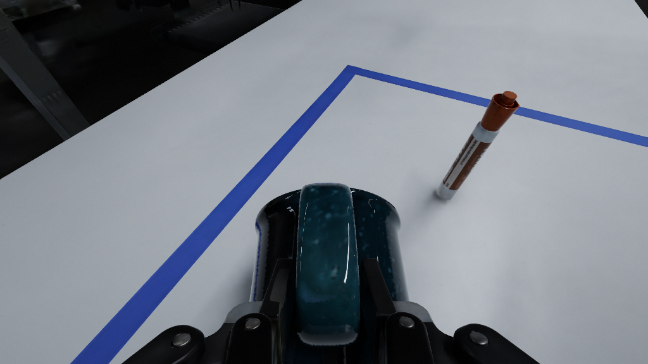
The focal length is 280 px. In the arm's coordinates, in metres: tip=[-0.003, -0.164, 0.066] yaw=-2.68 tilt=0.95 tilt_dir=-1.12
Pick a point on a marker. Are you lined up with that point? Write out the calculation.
Marker: pixel (455, 180)
Spot straight below the gripper: (327, 280)
Offset right in the picture ≈ 0.124 m
Offset up in the picture ≈ 0.121 m
Picture right, in the arm's axes = (cos(yaw), sin(yaw)) = (cos(-2.68), sin(-2.68)) = (-0.895, -0.445)
Picture up, in the arm's axes = (-sin(yaw), cos(yaw)) = (0.445, -0.895)
Move = offset right × picture right + offset up × picture up = 0.124 × (-0.895, -0.445) + 0.121 × (0.445, -0.895) = (-0.057, -0.163) m
Goal = tip + move = (-0.003, -0.164) + (-0.057, -0.163) = (-0.060, -0.327) m
Distance to move = √((-0.057)² + (-0.163)²) = 0.173 m
Lined up (within 0.02 m)? 0.173 ≥ 0.02, so no
